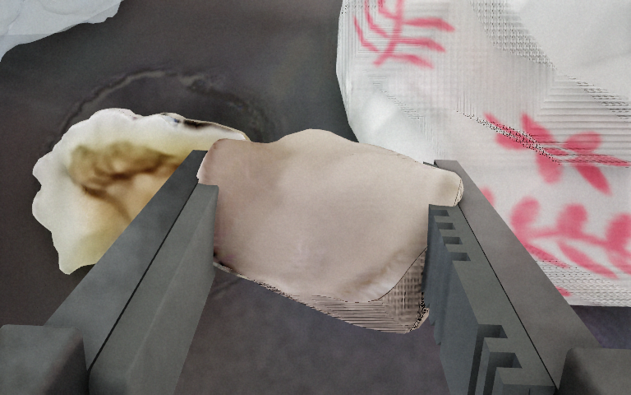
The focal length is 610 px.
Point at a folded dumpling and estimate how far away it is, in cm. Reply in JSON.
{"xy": [350, 259], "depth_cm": 7.9}
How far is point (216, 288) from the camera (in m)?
0.181
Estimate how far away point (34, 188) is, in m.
0.196
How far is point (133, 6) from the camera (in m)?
0.213
